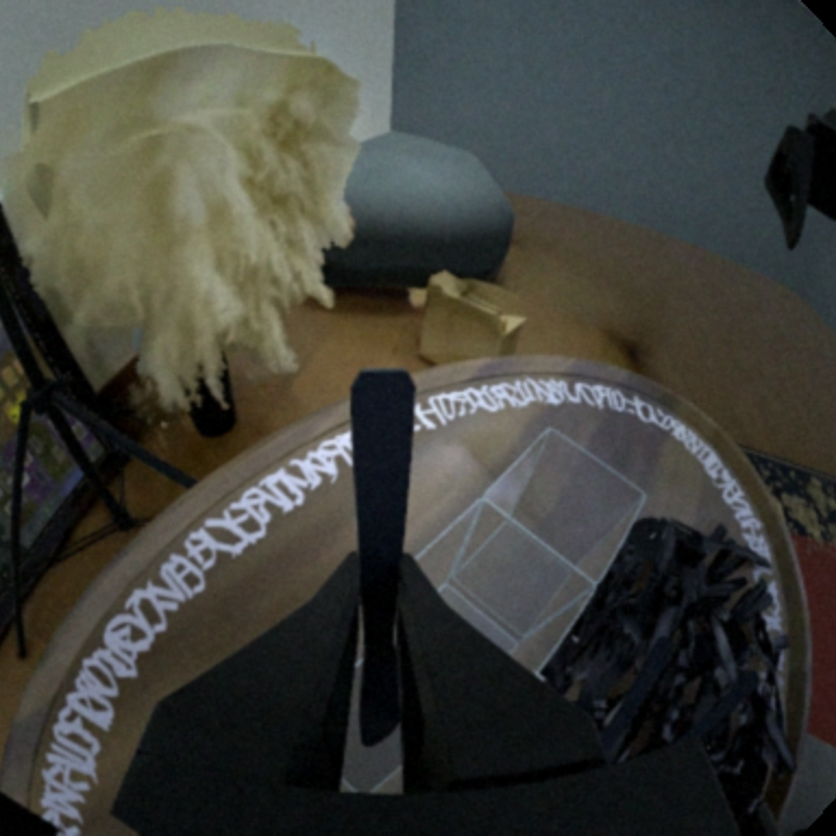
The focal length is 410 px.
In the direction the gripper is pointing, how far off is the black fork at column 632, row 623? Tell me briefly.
Approx. 6.7cm.

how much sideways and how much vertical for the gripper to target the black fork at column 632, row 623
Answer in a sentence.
The move is 17.0cm to the right and 12.8cm down.

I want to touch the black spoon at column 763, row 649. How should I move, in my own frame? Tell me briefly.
31.6cm to the right, 16.7cm down and 2.9cm forward.

